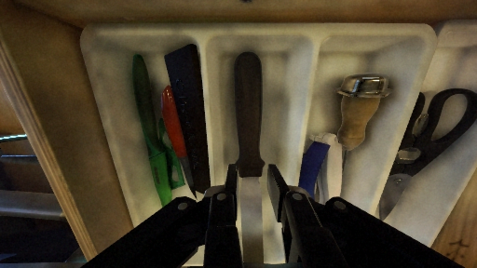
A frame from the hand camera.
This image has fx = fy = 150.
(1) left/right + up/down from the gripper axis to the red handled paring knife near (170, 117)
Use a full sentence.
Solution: To line the gripper up with the red handled paring knife near (170, 117) in its own frame, it should move 9.1 cm to the left and 3.8 cm up.
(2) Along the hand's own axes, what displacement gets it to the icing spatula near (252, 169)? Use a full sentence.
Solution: Using the gripper's own axes, the move from the fingertips to the icing spatula near (252, 169) is 0.5 cm to the right, 1.9 cm down and 4.2 cm forward.
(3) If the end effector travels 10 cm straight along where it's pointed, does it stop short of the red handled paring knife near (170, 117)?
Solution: no
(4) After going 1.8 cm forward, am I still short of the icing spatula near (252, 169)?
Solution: yes
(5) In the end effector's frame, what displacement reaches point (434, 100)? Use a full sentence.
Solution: The hand-frame displacement from the fingertips to point (434, 100) is 19.9 cm to the right, 5.9 cm up and 5.2 cm forward.
